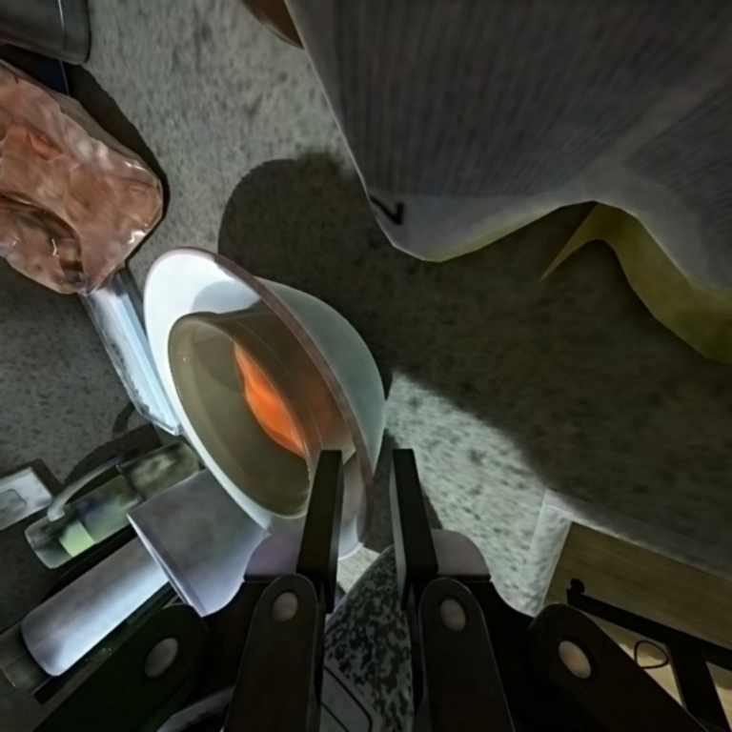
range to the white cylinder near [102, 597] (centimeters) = 28.9
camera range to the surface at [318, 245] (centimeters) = 13.3
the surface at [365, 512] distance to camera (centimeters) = 8.4
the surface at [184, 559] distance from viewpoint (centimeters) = 17.2
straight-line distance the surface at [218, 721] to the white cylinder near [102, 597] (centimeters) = 41.1
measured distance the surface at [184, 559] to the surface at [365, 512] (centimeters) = 17.1
